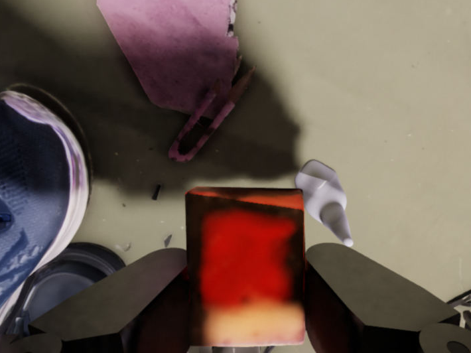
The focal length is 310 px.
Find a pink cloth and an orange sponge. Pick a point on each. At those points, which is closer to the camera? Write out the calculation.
Pink cloth: at (180, 38), depth ≈ 22.7 cm
Orange sponge: at (229, 259), depth ≈ 11.3 cm
Comparison: 11.3 < 22.7
Closer: orange sponge
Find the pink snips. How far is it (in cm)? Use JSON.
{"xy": [234, 91], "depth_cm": 24.1}
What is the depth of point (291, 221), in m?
0.108
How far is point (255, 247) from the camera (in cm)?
11.1
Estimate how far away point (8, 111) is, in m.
0.200
